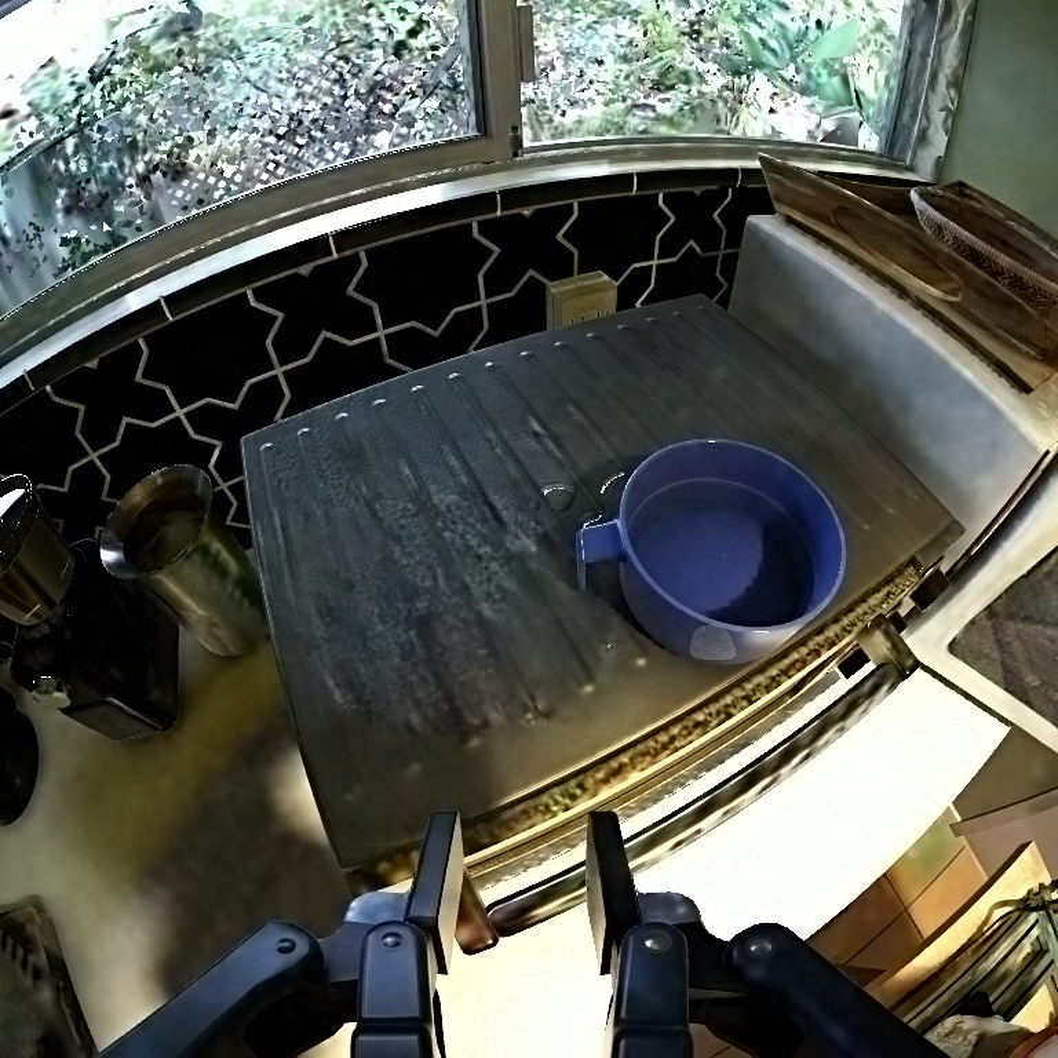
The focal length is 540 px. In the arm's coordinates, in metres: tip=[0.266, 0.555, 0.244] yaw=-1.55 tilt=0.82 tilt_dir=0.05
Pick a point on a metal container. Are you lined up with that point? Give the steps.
Metal container: pixel (208, 577)
Going straight down, the gripper lands at: (541, 864)
Offset right in the picture ≈ -0.299 m
Offset up in the picture ≈ 0.211 m
Picture right, in the arm's axes = (cos(yaw), sin(yaw)) = (cos(-1.55), sin(-1.55)) = (0.021, -1.000)
Picture up, in the arm's axes = (-sin(yaw), cos(yaw)) = (1.000, 0.021)
Move = offset right * picture right + offset up * picture up = -0.299 * (0.021, -1.000) + 0.211 * (1.000, 0.021) = (0.205, 0.303) m
Target = tip + move = (0.266, 0.555) + (0.205, 0.303) = (0.471, 0.858) m
Length of the move = sqrt(0.205^2 + 0.303^2) = 0.366 m
Lined up (within 0.02 m)? 0.366 >= 0.02, so no
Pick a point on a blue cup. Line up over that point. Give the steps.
Blue cup: pixel (688, 550)
Going straight down, the gripper lands at: (541, 864)
Offset right in the picture ≈ 0.074 m
Offset up in the picture ≈ 0.131 m
Picture right, in the arm's axes = (cos(yaw), sin(yaw)) = (cos(-1.55), sin(-1.55)) = (0.021, -1.000)
Picture up, in the arm's axes = (-sin(yaw), cos(yaw)) = (1.000, 0.021)
Move = offset right * picture right + offset up * picture up = 0.074 * (0.021, -1.000) + 0.131 * (1.000, 0.021) = (0.133, -0.071) m
Target = tip + move = (0.266, 0.555) + (0.133, -0.071) = (0.399, 0.484) m
Length of the move = sqrt(0.133^2 + (-0.071)^2) = 0.151 m
Lined up before moving (within 0.02 m)? 0.151 >= 0.02, so no
